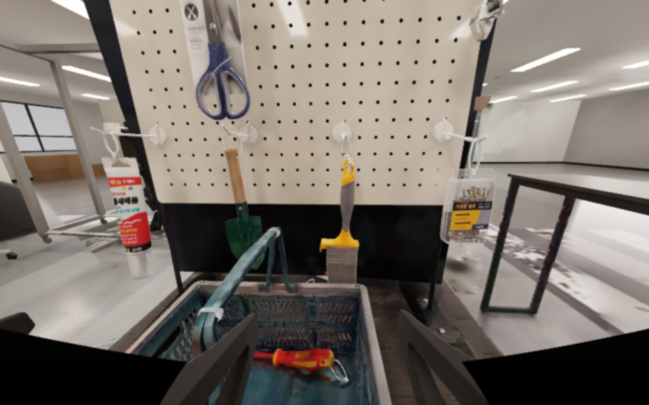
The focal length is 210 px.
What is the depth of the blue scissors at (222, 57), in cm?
29.2
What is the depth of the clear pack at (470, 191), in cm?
29.1
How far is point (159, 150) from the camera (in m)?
0.41
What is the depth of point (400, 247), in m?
0.55
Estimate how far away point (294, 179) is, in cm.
40.4
